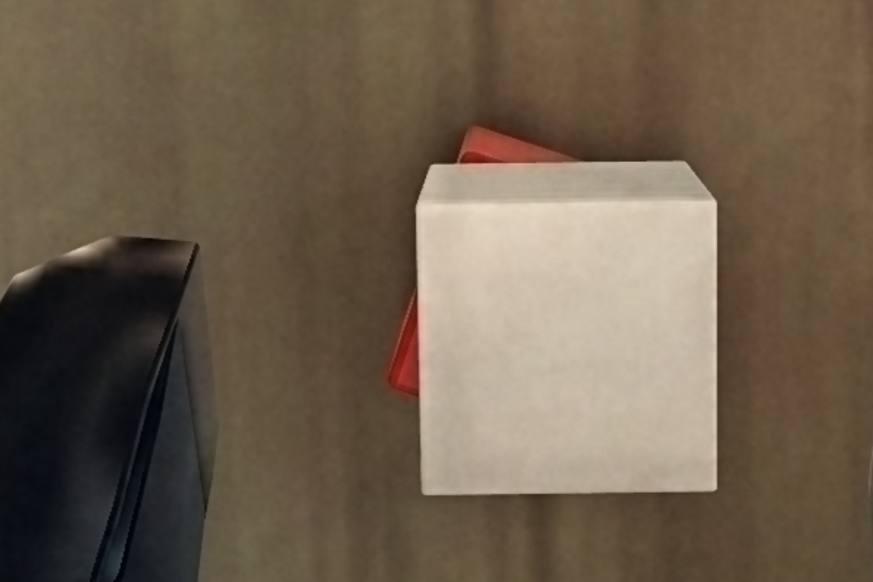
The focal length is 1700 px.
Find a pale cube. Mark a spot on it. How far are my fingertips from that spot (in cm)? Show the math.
Where the fingertips would meet: at (542, 344), depth ≈ 13.3 cm
Pale cube: at (562, 343), depth ≈ 16.2 cm
Ahead = object depth − fingertip depth = 16.2 − 13.3 = 2.9 cm
Right of the fingertips ≈ 0.2 cm
Down from the fingertips ≈ 0.4 cm
Straight-line distance = √(ahead² + right² + down²) = √(2.9² + 0.2² + 0.4²) = 2.9 cm
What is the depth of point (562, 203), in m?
0.161
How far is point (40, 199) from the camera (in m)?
0.218
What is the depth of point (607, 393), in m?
0.162
